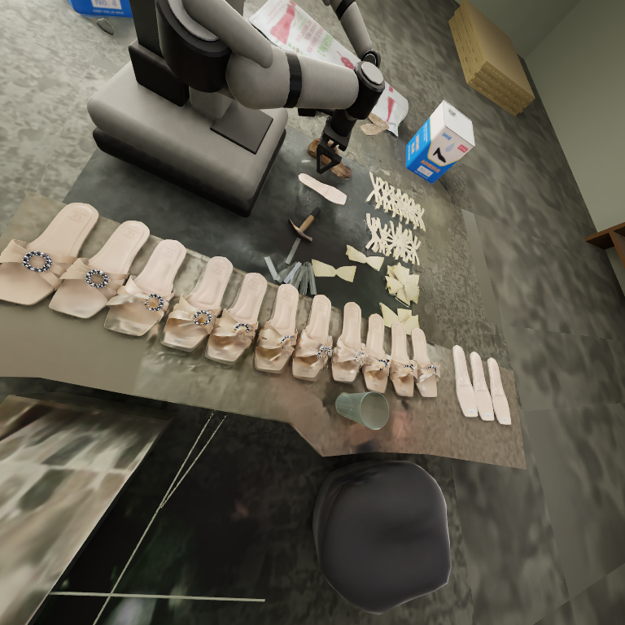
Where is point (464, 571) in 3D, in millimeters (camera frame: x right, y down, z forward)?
(556, 949, 842)

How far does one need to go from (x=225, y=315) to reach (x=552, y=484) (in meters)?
1.739

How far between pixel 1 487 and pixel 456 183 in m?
2.285

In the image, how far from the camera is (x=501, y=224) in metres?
1.682

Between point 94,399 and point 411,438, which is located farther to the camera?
point 411,438

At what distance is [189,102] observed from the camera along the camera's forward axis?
0.720 meters

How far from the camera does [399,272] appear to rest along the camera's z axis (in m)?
1.117

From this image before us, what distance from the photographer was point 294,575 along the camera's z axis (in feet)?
2.121

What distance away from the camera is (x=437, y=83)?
75.77 inches

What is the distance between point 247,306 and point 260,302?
35 millimetres

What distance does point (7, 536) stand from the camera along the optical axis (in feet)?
1.254

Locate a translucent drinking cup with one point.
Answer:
(372, 402)

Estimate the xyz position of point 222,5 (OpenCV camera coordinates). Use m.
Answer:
(-0.104, -0.356, 0.266)

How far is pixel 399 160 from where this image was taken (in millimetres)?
1401

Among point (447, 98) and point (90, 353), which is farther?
point (447, 98)

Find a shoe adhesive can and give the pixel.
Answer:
(449, 138)

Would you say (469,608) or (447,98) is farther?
(447,98)

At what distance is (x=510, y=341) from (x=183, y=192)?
179.3cm

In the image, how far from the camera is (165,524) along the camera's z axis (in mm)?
575

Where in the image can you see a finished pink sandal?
(233, 338)
